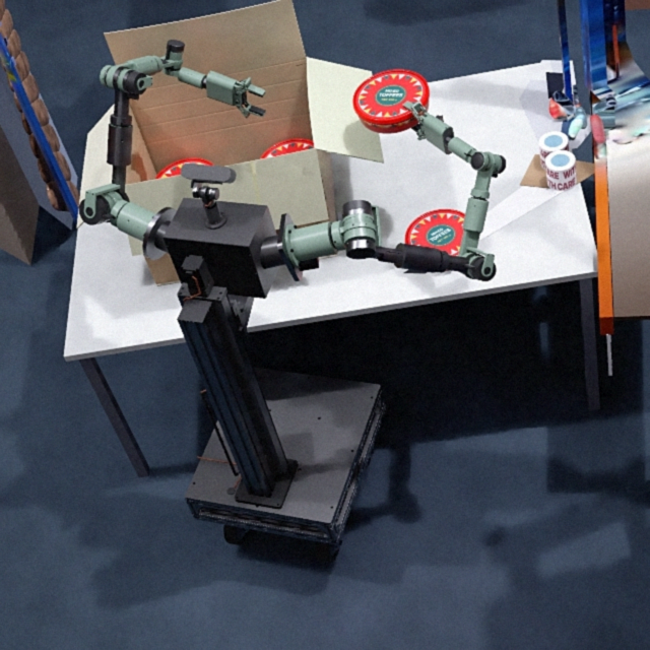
<question>Is the point at 453,306 nearer the camera than the point at 473,540, or is it the reverse?</question>
<answer>The point at 473,540</answer>
<question>What's the depth to the tape roll seen at 568,172? Answer in m.</question>
<answer>4.57 meters</answer>
<question>Depth comparison between the point at 158,373 and the point at 195,477: which is farther?</question>
<answer>The point at 158,373</answer>
<question>nearer the camera? the point at 219,361 or the point at 37,134</question>
<answer>The point at 219,361</answer>
<question>Taking depth into account, what's the distance between the point at 195,477 and the tape roll seen at 568,172? Answer in m.</question>
<answer>1.63 meters</answer>
